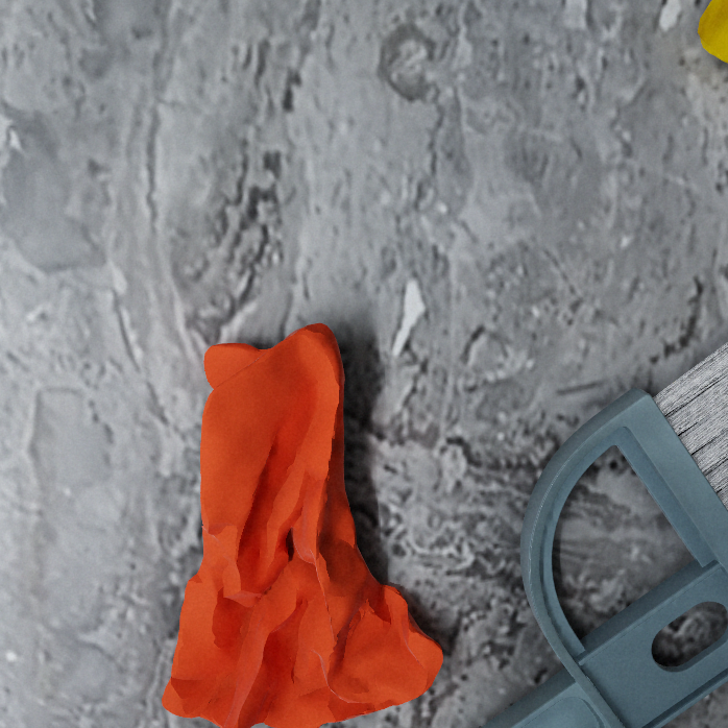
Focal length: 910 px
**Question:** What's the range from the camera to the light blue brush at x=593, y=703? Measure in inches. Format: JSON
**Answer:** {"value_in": 7.8}

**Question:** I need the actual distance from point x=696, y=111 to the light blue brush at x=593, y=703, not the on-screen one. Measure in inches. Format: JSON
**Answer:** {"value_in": 5.0}

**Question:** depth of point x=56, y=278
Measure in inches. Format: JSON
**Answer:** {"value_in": 7.2}

